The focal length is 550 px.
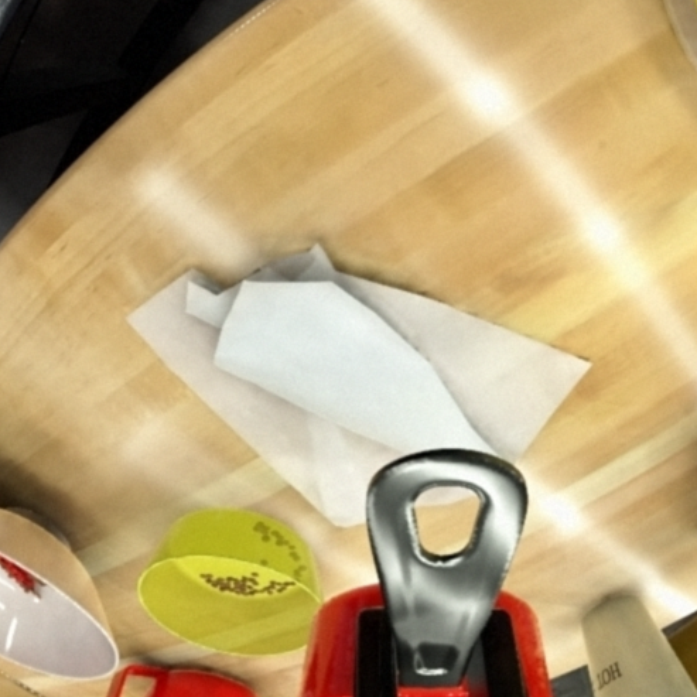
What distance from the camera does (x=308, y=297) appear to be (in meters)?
0.233

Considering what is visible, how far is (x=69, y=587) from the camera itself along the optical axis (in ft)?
0.907

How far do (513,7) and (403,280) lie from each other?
13.0 cm

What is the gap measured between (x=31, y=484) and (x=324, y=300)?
0.253 meters

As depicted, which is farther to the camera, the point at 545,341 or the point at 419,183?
the point at 545,341

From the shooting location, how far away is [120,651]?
441 millimetres

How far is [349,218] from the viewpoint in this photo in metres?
0.231

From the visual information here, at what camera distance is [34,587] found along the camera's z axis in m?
0.358

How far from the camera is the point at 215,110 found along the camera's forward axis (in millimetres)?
208

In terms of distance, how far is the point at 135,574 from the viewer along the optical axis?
1.210 ft

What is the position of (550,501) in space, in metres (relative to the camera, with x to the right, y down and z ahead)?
(0.126, 0.099, 0.321)

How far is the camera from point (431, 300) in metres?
0.247

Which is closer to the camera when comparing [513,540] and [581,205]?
[513,540]

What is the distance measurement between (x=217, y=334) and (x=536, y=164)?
168 millimetres

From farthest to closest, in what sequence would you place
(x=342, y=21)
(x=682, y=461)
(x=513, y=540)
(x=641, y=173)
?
1. (x=682, y=461)
2. (x=641, y=173)
3. (x=342, y=21)
4. (x=513, y=540)

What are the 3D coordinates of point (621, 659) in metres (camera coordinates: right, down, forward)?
(0.199, 0.244, 0.335)

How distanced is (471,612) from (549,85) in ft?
0.667

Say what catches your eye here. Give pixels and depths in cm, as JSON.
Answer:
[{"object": "white napkins", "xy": [342, 364], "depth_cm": 25.4}]
